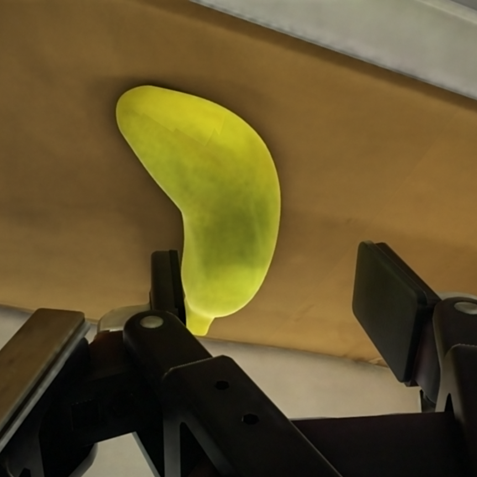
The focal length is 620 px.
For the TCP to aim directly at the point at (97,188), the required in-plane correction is 0.048 metres to the left and 0.014 metres up.
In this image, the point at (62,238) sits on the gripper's left.
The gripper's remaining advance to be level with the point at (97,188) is 0.035 metres.
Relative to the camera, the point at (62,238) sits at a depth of 0.211 metres.
